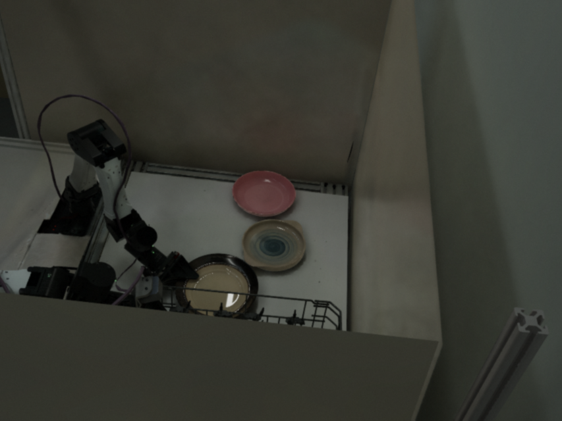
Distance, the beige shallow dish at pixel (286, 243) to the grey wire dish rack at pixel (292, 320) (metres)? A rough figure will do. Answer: 0.3
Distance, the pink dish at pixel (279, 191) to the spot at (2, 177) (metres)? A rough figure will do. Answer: 0.9
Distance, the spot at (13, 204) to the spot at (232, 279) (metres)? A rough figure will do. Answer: 0.7
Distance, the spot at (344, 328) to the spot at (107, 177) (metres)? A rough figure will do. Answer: 0.7
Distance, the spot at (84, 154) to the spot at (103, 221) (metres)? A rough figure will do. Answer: 0.4
